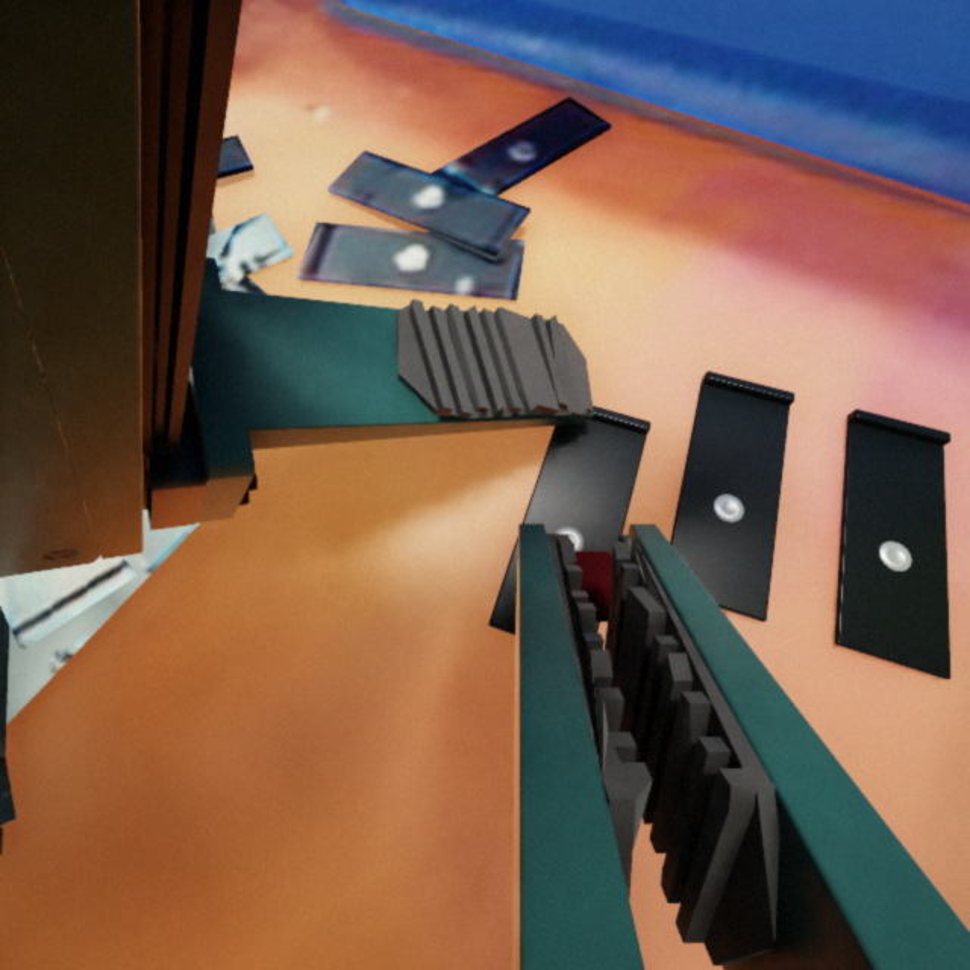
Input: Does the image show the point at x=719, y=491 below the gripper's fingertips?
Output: No.
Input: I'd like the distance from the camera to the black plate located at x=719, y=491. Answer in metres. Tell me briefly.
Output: Somewhere near 0.116 m.
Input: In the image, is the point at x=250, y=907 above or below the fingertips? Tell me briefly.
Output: In the image, the point at x=250, y=907 is below the fingertips.
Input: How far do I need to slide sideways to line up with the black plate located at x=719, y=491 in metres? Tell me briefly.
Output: It's 0.038 m right.
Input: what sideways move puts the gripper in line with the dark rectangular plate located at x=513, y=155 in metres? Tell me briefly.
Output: About 0.007 m left.
